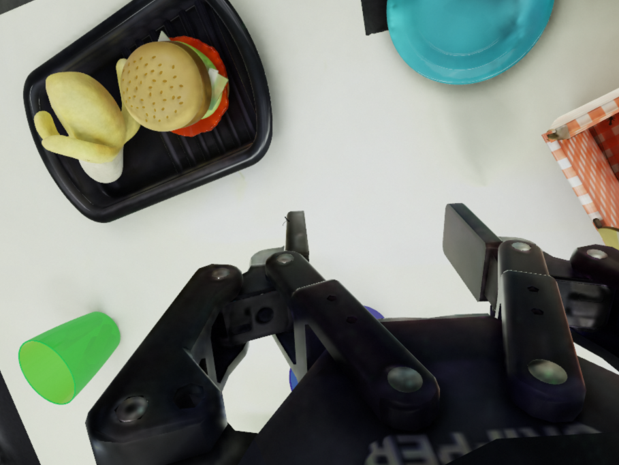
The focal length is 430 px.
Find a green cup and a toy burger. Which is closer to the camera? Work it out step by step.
Green cup: pixel (54, 363), depth ≈ 48.8 cm
Toy burger: pixel (186, 93), depth ≈ 31.0 cm
Depths: 31.0 < 48.8
Answer: toy burger
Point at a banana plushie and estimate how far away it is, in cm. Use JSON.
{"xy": [80, 107], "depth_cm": 32.9}
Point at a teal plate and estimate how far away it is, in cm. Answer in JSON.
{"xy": [457, 20], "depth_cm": 28.4}
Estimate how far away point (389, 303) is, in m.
0.368
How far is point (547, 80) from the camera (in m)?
0.278
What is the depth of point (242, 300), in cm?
11.9
